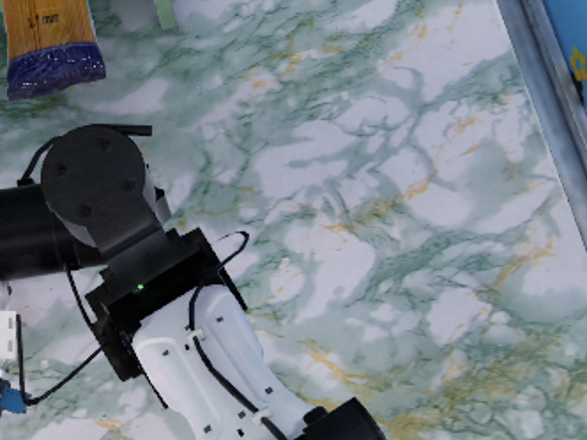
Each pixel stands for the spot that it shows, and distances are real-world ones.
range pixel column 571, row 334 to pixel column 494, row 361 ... 2.6 inches
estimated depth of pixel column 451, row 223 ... 36.3 inches
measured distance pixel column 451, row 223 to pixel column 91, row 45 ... 13.1 inches
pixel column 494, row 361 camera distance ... 35.2 inches
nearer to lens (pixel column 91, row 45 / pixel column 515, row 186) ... pixel column 91, row 45
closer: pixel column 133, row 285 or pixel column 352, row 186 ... pixel column 133, row 285
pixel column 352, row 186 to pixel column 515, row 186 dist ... 5.3 inches
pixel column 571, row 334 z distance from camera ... 35.5 inches
